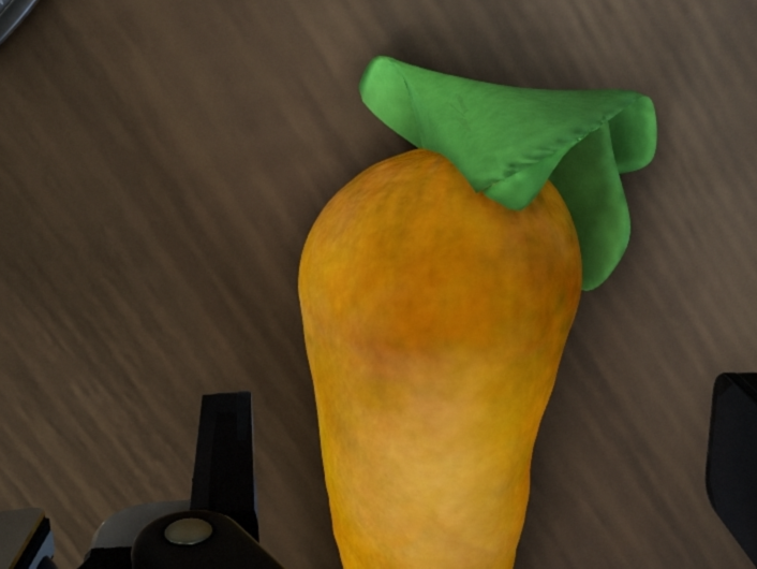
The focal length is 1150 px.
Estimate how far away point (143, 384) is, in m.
0.203
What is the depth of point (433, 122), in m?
0.169
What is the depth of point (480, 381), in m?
0.162
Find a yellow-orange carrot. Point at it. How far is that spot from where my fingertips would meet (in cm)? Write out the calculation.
Where the fingertips would meet: pixel (475, 418), depth ~ 17.3 cm
Yellow-orange carrot: pixel (469, 239), depth ~ 15.8 cm
Forward = object depth - fingertip depth = 15.8 - 17.3 = -1.5 cm
Right of the fingertips ~ -0.3 cm
Down from the fingertips ~ -2.7 cm
Total distance = sqrt(forward**2 + right**2 + down**2) = sqrt((-1.5)**2 + (-0.3)**2 + (-2.7)**2) = 3.1 cm
